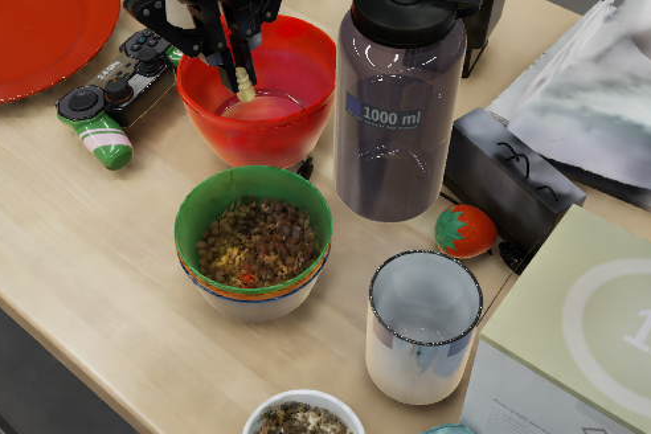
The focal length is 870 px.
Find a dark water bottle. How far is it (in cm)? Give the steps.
Location: (414, 129)
Endpoints: (335, 113), (452, 123)
Size in the image = sqrt((452 - 335)^2 + (123 - 113)^2) = 117 px
Physical size: about 8.8 cm
Distance from the camera = focal length * physical size / size in the image = 870 * 8.8 / 117 = 65.4 cm
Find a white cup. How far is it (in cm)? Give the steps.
Location: (405, 306)
Endpoints: (419, 404), (428, 250)
Size in the image = sqrt((428 - 419)^2 + (404 - 250)^2) = 154 px
Physical size: about 11.0 cm
Distance from the camera = focal length * physical size / size in the image = 870 * 11.0 / 154 = 62.1 cm
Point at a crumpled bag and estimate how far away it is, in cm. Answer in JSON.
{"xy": [613, 126], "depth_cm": 71.5}
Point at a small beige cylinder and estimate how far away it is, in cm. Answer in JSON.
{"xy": [244, 84], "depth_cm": 64.3}
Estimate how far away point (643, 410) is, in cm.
44.8
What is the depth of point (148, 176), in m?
0.772
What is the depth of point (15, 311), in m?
0.700
